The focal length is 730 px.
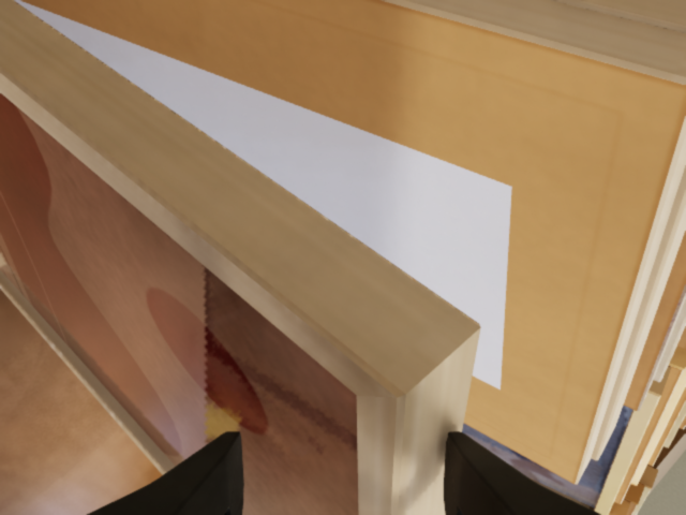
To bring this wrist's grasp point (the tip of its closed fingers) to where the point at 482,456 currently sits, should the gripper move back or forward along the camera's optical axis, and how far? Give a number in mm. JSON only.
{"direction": "back", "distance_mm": 22}

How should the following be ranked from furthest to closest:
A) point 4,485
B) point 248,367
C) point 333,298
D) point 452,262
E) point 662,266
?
point 4,485 → point 452,262 → point 662,266 → point 248,367 → point 333,298

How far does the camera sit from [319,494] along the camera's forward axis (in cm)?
17.8

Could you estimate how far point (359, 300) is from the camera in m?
0.118

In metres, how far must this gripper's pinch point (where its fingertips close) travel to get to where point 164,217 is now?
0.057

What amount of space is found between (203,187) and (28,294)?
0.877 ft

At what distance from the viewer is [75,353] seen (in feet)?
1.169

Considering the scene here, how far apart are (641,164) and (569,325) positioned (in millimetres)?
72

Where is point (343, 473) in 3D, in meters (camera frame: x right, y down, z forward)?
(0.000, 0.047, 0.157)

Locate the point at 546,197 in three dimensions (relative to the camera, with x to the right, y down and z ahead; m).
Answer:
(0.050, -0.015, 0.179)

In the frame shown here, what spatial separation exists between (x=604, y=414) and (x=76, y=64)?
0.685 ft

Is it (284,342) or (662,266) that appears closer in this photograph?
(284,342)

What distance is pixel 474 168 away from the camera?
7.38 inches

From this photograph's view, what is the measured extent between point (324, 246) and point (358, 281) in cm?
1.0

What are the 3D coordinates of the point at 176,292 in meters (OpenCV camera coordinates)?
(-0.041, 0.009, 0.177)

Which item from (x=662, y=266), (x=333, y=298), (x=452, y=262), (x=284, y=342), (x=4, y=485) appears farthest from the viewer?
(x=4, y=485)

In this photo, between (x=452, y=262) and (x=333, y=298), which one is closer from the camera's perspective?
(x=333, y=298)

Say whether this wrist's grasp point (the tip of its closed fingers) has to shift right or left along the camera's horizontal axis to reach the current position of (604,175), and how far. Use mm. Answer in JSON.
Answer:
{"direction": "right", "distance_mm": 58}

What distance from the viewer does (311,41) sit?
0.620 feet

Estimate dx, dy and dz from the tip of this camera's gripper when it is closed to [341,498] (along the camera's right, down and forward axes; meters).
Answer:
(-0.001, 0.018, 0.033)

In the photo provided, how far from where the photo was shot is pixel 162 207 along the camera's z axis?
0.451 ft

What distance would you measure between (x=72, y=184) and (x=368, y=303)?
0.368 ft

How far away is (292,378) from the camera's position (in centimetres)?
14.9

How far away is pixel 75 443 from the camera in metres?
0.542

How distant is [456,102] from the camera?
6.83 inches

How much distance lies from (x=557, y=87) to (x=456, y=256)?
8.0cm

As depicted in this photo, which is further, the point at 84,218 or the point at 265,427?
the point at 84,218
